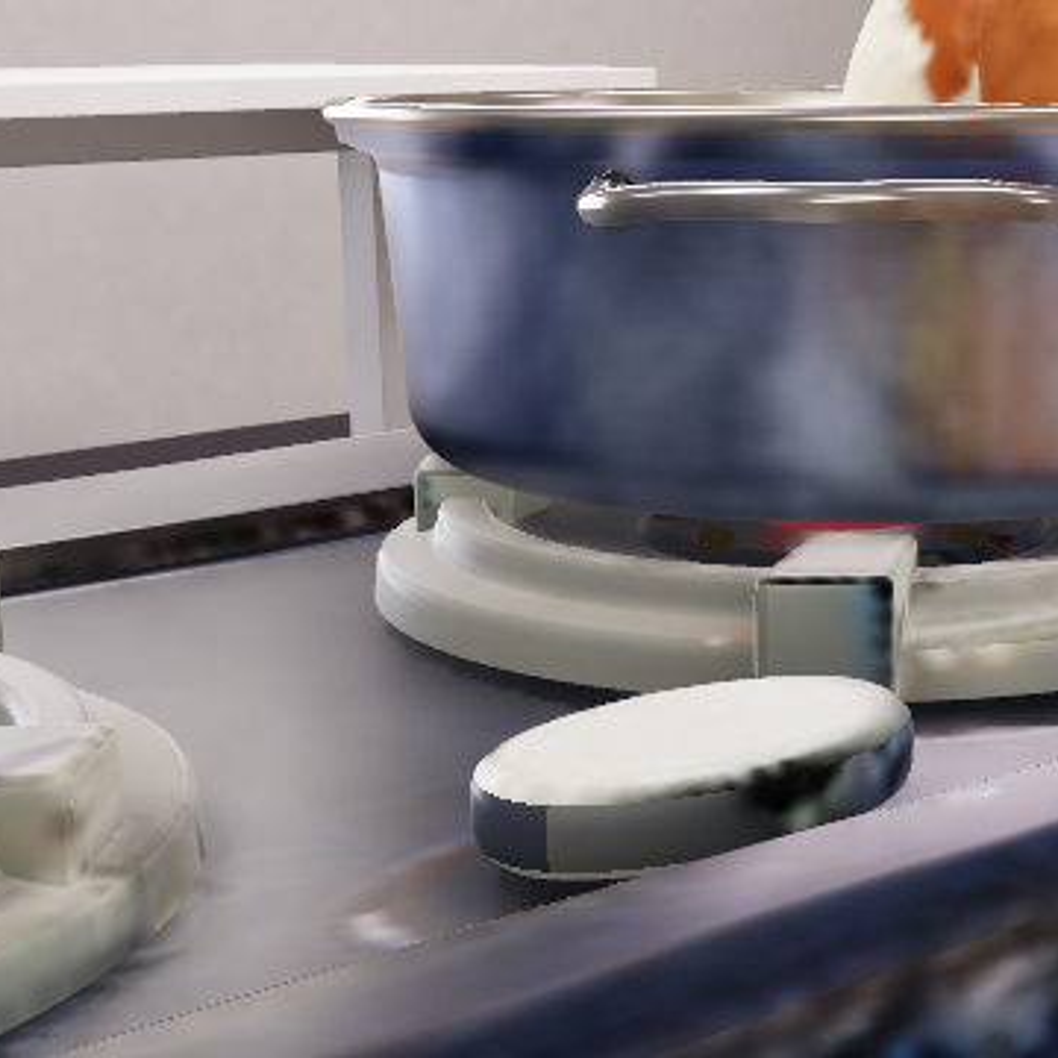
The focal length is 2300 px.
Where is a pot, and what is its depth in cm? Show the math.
Location: (812, 324)
Edges: (877, 105), (877, 522)
Size in the image = 522 − 105 = 417 px
Physical size ≈ 3.3 cm
Distance from the camera = focal length × physical size / size in the image = 2300 × 3.3 / 417 = 18.2 cm
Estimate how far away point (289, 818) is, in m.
0.150
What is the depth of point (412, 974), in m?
0.115
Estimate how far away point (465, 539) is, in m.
0.194
